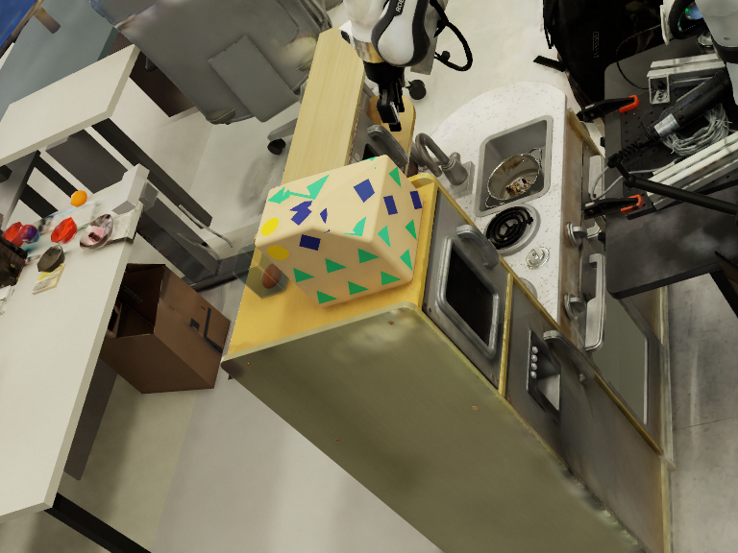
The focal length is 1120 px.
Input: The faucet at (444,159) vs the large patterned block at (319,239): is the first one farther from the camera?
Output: yes
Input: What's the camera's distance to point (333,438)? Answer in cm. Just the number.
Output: 200
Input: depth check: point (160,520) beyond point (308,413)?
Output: yes
